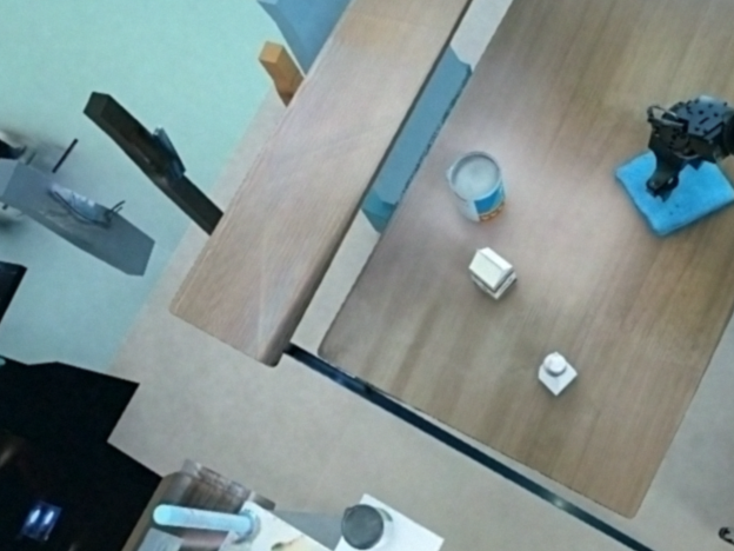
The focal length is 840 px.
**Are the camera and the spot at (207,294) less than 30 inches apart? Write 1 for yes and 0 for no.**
0

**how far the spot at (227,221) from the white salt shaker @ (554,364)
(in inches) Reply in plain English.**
From the spot at (227,221) to the white salt shaker @ (554,364) it is 18.0 inches.

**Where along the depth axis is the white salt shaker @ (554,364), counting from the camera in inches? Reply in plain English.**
The camera's distance to the white salt shaker @ (554,364) comes out to 38.7 inches.

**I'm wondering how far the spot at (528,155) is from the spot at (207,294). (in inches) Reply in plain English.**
The actual distance between the spot at (207,294) and the spot at (528,155) is close to 18.4 inches.

